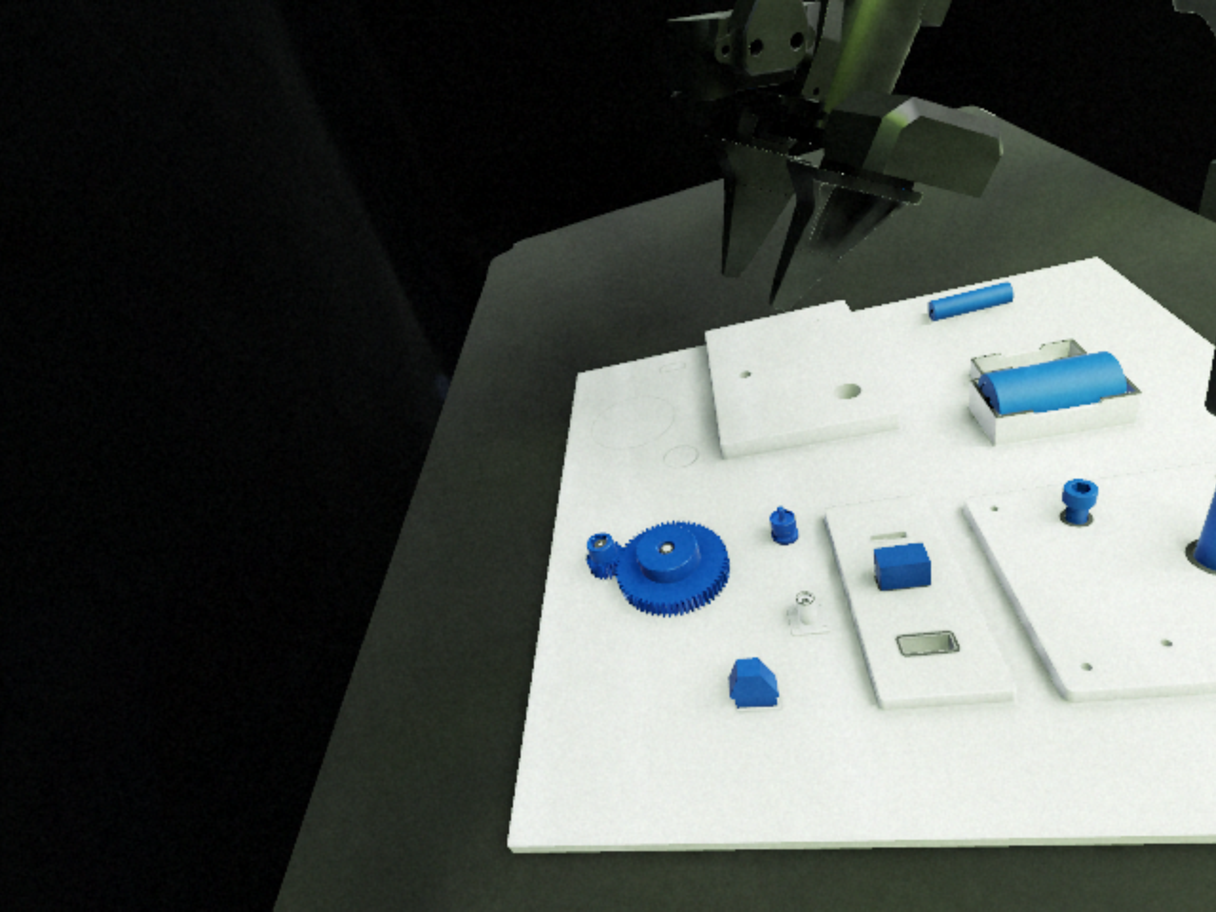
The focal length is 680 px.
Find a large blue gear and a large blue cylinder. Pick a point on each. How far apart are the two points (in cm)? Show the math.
Large blue gear: at (681, 588), depth ≈ 35.5 cm
Large blue cylinder: at (1072, 375), depth ≈ 35.3 cm
Offset in the image plane ≈ 23.2 cm
Depth offset = 35.5 - 35.3 = 0.2 cm
Straight-line distance = √(offset in the image plane² + depth offset²) = √(23.2² + 0.2²) = 23.2 cm
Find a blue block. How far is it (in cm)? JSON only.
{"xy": [903, 565], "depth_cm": 30.5}
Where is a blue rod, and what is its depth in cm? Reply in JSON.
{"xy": [964, 299], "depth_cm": 46.6}
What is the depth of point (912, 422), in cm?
40.9
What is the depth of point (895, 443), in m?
0.400
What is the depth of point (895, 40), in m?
0.301
